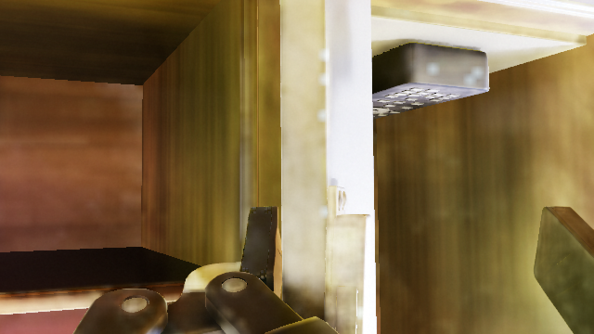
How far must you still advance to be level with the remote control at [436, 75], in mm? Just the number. 175
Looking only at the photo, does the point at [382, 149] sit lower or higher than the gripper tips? higher
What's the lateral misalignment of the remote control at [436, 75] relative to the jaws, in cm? right: 4.7
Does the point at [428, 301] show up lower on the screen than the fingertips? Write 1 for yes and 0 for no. 1
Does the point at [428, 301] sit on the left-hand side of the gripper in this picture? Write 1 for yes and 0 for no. 0
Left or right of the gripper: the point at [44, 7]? left
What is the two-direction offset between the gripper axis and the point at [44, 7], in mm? left: 149, then up: 44
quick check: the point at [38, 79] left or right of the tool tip left
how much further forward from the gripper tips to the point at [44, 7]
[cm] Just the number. 14.7
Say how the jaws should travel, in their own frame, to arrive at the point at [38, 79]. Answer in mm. left: 215, then down: 23, then forward: 289
